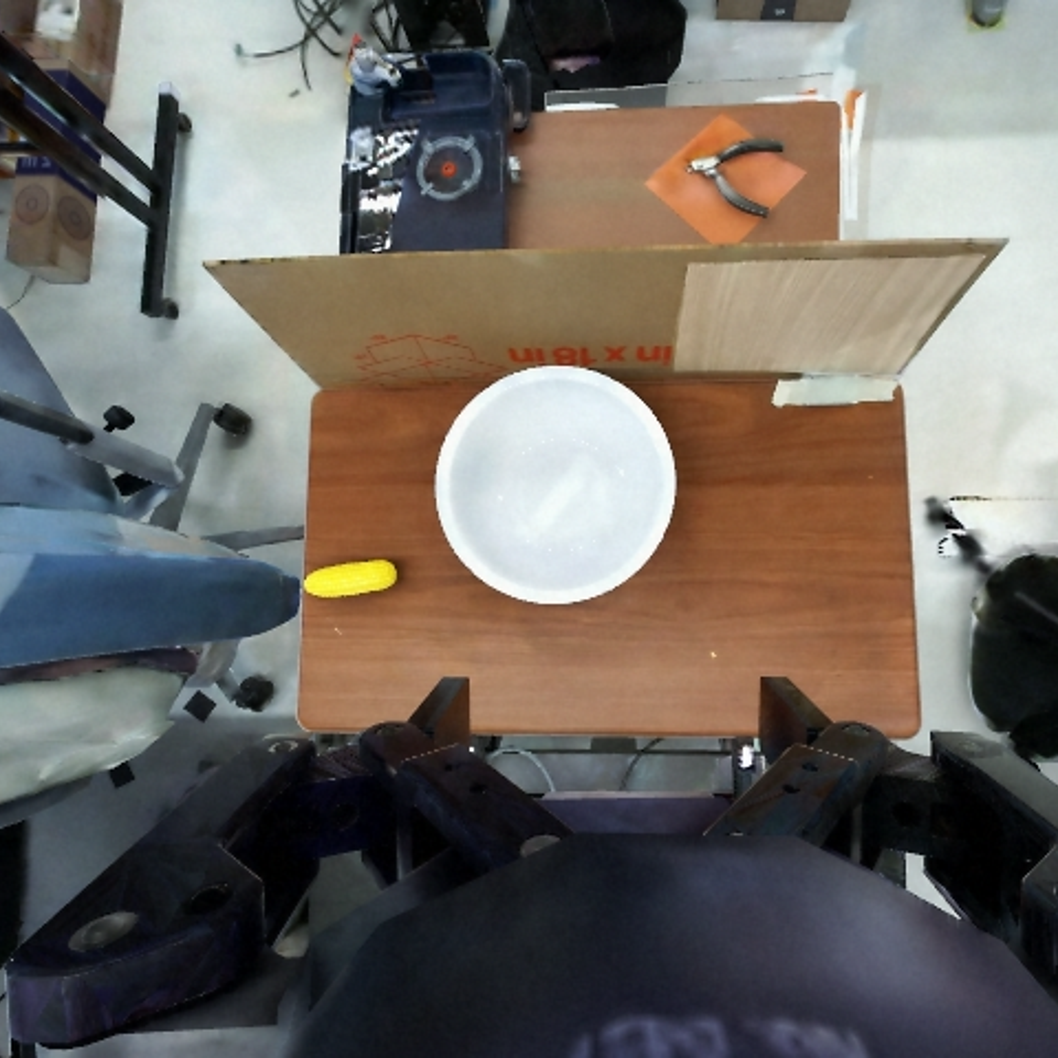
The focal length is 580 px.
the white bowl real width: 0.208m
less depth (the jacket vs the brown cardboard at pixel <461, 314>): the brown cardboard
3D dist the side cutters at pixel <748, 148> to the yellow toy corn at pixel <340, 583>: 0.683m
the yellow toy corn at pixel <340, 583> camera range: 0.551m
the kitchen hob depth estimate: 0.719m
